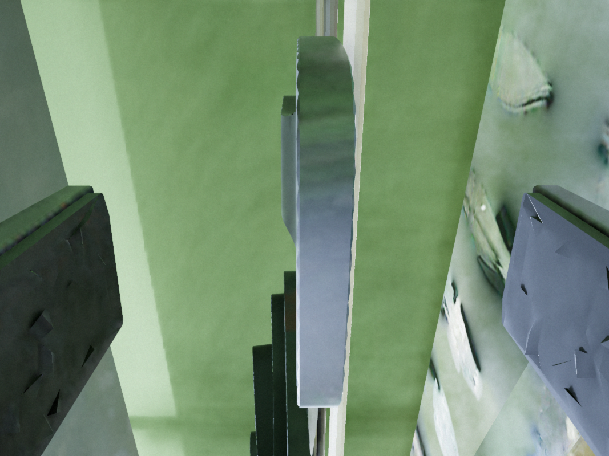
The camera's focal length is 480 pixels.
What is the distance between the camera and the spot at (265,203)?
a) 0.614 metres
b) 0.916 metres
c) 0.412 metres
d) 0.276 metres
b) 0.916 metres

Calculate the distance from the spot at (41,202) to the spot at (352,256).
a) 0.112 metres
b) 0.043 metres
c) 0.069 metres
c) 0.069 metres

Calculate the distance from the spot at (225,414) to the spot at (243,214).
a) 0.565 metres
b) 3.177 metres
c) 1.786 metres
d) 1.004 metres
a) 0.565 metres

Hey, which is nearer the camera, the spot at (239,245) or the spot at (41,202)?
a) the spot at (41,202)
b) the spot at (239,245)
a) the spot at (41,202)

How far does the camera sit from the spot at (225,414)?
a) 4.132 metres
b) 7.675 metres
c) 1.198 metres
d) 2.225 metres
c) 1.198 metres

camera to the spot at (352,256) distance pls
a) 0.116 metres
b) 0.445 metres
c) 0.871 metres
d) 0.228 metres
a) 0.116 metres

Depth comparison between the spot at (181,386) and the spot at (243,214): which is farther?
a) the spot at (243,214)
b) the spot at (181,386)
b) the spot at (181,386)

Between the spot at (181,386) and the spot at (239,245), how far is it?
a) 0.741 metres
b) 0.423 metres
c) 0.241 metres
b) 0.423 metres

